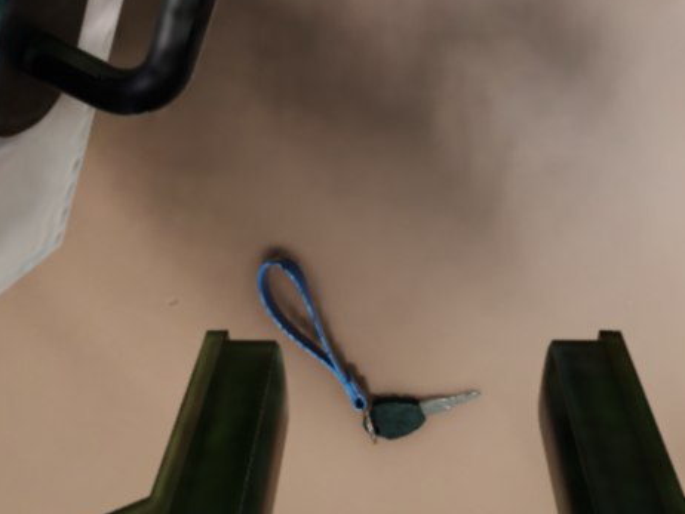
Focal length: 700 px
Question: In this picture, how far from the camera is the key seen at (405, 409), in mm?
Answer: 371

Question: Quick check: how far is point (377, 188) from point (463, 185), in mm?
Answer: 39

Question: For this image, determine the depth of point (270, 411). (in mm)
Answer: 136

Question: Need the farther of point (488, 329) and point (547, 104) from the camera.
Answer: point (488, 329)

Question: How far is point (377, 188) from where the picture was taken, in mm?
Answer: 322

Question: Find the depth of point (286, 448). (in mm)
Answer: 414

